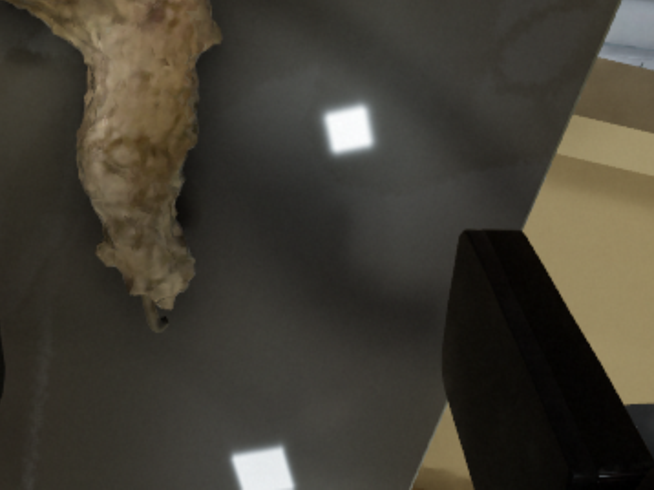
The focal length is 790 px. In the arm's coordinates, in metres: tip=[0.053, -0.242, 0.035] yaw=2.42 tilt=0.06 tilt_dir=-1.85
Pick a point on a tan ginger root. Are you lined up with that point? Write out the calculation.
Tan ginger root: pixel (132, 94)
Going straight down, the gripper lands at: (238, 125)
Offset right in the picture ≈ -0.018 m
Offset up in the picture ≈ 0.010 m
Picture right, in the arm's axes = (cos(yaw), sin(yaw)) = (cos(2.42), sin(2.42)) = (-0.751, 0.661)
Picture up, in the arm's axes = (-sin(yaw), cos(yaw)) = (-0.661, -0.751)
Move = offset right × picture right + offset up × picture up = -0.018 × (-0.751, 0.661) + 0.010 × (-0.661, -0.751) = (0.007, -0.019) m
New position = tip + move = (0.053, -0.242) + (0.007, -0.019) = (0.060, -0.261) m
Distance to move = √(0.007² + (-0.019)²) = 0.02025 m
Lined up (within 0.02 m)? 0.02025 ≥ 0.02, so no
